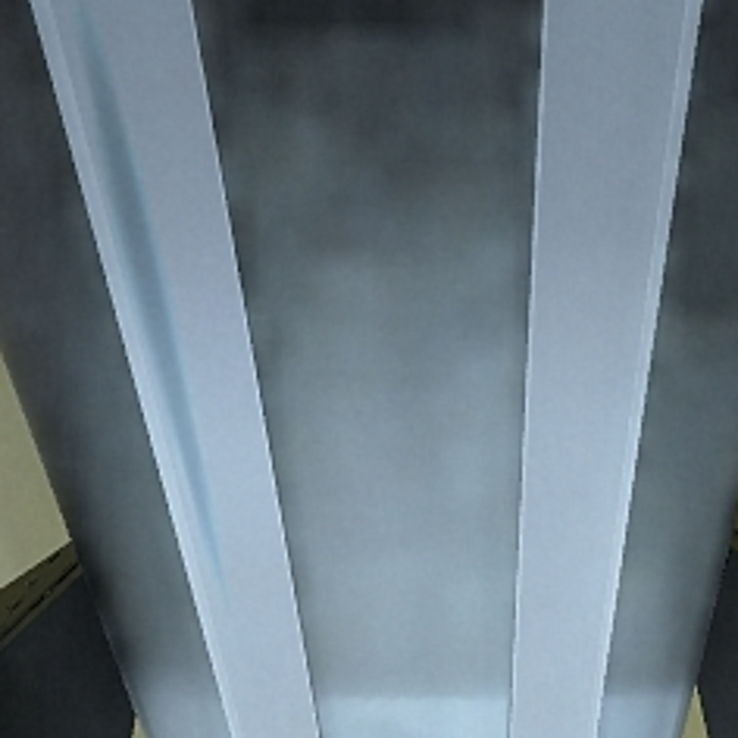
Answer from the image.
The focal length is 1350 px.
point (733, 720) depth (mm)	126
range to point (308, 198) (mm)	92
distant one of point (417, 354), point (714, 658)	point (714, 658)
Euclidean distance point (498, 623) to point (417, 354) (mm)	37
viewer distance to point (136, 617) (mm)	128
